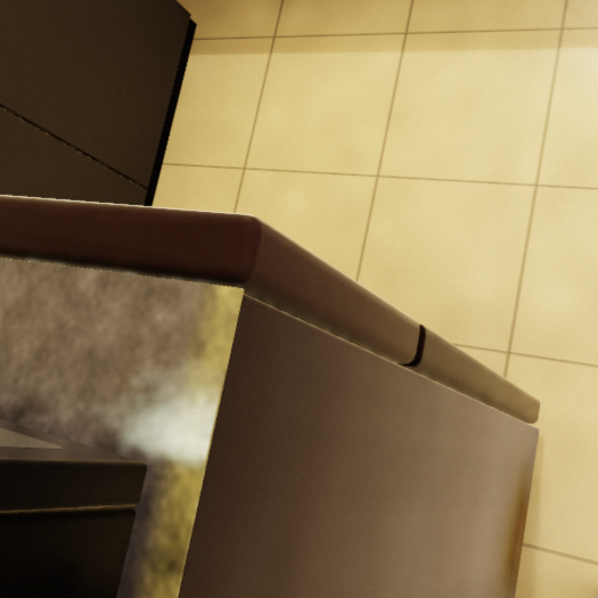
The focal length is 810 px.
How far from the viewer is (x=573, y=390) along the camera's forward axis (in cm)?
175.9

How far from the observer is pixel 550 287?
182.6cm

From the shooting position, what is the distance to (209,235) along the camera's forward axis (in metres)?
0.602

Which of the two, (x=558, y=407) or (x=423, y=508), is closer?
(x=423, y=508)

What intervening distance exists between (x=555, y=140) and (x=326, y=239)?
0.608 metres

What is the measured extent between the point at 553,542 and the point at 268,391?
1.293 m

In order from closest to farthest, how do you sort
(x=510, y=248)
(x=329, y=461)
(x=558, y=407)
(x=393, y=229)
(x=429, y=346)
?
1. (x=329, y=461)
2. (x=429, y=346)
3. (x=558, y=407)
4. (x=510, y=248)
5. (x=393, y=229)

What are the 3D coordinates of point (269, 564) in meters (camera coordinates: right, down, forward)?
(-0.024, 0.216, 0.666)

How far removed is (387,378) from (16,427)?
1.355 feet

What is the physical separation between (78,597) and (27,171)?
1.565 metres

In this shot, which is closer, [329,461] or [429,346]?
[329,461]

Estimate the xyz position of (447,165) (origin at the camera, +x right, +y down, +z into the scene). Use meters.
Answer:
(0.366, -0.329, 1.996)

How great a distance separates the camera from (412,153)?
204.3 cm

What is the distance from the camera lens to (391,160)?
206.4 centimetres

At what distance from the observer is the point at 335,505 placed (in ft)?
2.549

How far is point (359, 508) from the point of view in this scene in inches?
32.86

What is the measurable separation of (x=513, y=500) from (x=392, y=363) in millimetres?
818

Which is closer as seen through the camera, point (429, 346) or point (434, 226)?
point (429, 346)

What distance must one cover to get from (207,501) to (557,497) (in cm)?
133.8

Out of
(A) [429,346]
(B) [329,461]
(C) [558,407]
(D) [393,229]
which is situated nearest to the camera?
(B) [329,461]

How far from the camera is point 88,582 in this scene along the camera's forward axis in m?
0.504

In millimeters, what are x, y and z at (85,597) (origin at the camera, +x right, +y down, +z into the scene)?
(-131, 183, 504)

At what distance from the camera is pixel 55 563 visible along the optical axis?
476mm
